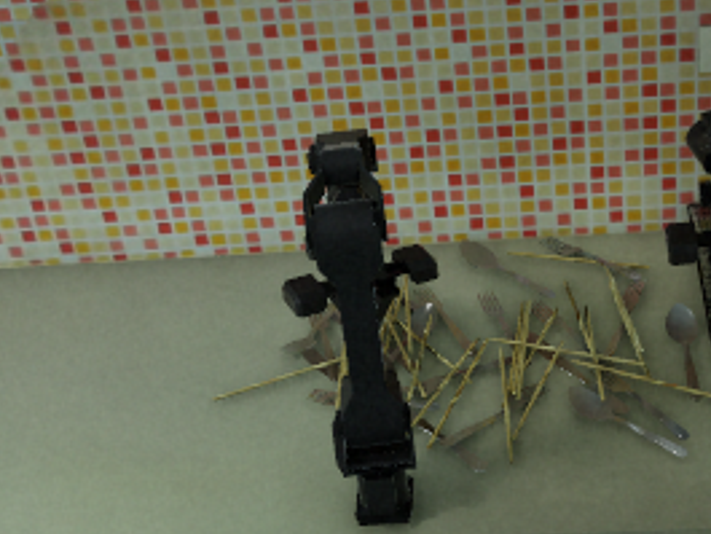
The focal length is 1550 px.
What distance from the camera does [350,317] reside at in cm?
164.7

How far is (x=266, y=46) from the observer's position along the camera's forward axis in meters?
2.08

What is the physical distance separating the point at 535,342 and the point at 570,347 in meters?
0.05

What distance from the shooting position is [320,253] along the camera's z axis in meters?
1.58

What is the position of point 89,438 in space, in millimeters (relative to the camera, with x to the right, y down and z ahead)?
(-332, 215, 1976)

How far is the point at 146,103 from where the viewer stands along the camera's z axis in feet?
7.04

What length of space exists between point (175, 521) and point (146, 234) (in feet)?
1.86

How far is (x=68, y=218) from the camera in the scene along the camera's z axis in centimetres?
226.6

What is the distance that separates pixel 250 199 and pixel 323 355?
11.38 inches

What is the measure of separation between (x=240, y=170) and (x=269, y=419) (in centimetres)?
40.6

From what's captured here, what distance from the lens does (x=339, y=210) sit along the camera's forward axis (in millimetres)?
1580

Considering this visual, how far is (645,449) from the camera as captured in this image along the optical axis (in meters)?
1.83

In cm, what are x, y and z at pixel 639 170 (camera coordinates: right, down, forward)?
(39.6, -13.5, 214.5)

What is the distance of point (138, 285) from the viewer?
224.5 cm

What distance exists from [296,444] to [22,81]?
64.2 cm

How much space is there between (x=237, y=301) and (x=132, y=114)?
0.30 m

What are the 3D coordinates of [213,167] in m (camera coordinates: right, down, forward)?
(-0.199, -0.139, 2.197)

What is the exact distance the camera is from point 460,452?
1864 millimetres
